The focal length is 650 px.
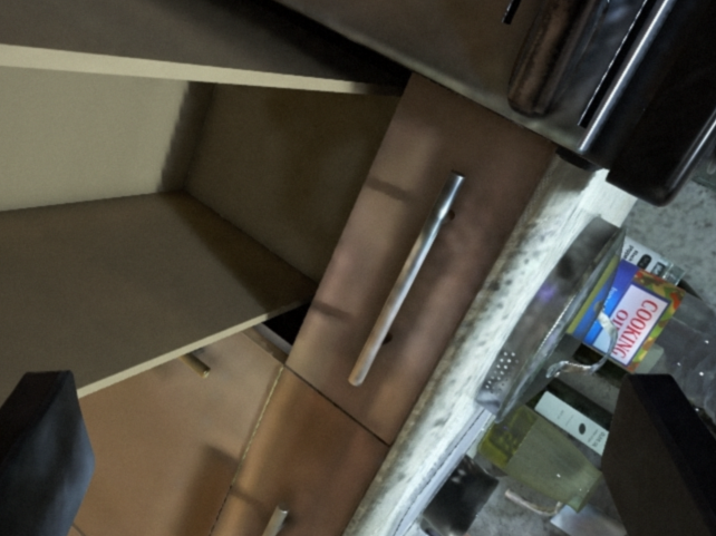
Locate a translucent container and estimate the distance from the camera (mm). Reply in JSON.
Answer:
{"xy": [535, 441], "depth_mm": 1026}

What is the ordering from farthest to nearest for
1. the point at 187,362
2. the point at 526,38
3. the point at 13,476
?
1. the point at 187,362
2. the point at 526,38
3. the point at 13,476

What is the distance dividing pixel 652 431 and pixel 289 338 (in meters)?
0.58

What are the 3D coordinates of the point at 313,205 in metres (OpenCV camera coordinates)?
(-0.047, -0.067, 0.697)

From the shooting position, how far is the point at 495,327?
0.49 m

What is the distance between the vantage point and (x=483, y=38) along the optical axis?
355 millimetres

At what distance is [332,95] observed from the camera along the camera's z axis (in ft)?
2.17

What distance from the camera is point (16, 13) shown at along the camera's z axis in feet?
1.02

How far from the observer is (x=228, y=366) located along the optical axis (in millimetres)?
663

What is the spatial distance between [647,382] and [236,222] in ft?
2.25

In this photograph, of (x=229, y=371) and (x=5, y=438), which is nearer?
(x=5, y=438)

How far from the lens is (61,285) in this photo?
0.53 metres

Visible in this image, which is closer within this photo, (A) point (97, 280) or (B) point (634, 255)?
(A) point (97, 280)

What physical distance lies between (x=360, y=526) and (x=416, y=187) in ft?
0.99

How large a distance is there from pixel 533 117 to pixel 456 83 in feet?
0.16

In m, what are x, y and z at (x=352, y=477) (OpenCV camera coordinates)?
(-0.005, 0.196, 0.610)

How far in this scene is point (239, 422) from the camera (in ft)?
2.20

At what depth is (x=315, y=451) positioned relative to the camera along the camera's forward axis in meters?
0.63
